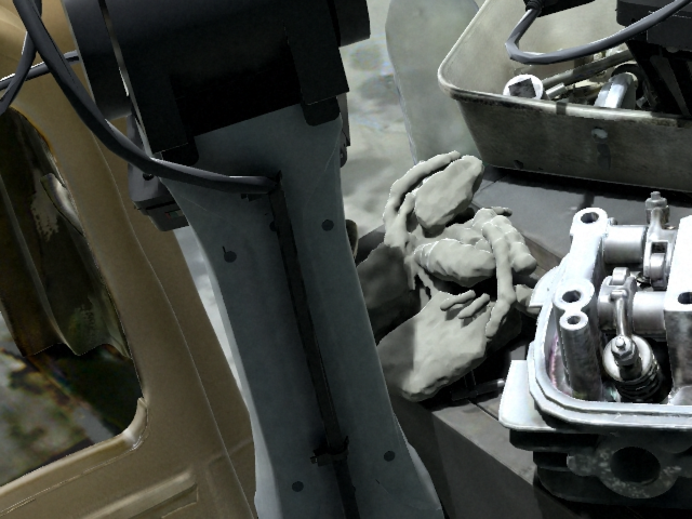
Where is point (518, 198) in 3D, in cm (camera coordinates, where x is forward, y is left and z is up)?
(137.1, -9.1, 3.2)

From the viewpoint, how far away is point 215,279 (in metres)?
0.859

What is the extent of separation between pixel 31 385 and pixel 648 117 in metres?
0.697

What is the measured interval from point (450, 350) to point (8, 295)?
0.675m

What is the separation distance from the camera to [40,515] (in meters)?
1.498

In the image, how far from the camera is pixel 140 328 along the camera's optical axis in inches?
58.55

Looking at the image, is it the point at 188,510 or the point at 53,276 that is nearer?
the point at 188,510

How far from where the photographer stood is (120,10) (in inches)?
31.32

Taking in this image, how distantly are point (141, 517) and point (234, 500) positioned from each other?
6.4 centimetres

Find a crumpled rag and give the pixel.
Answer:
(412, 304)

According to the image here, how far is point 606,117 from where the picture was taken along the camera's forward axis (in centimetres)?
131.2

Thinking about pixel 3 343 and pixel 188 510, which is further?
pixel 3 343

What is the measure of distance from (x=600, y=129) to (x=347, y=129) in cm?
18.9

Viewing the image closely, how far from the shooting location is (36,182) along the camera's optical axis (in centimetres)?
176.4

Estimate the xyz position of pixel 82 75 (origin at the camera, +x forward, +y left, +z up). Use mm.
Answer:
(1437, 146, 102)

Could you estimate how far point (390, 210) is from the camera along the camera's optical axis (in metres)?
1.300

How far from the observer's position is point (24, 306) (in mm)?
1859

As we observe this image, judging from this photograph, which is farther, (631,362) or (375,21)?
(375,21)
